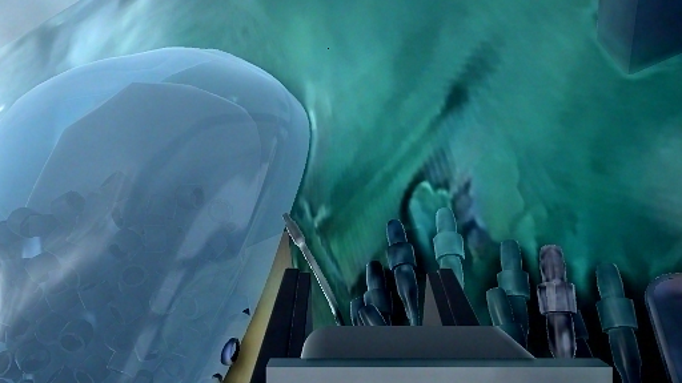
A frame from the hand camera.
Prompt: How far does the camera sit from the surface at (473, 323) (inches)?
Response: 4.4 in

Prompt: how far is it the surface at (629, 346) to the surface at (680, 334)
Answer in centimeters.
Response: 1.9 cm

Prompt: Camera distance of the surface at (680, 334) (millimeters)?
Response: 192 mm

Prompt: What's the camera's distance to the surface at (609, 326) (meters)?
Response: 0.202 m

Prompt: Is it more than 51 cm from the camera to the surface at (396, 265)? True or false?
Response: false

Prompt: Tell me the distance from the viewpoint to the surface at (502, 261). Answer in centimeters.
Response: 23.4 cm

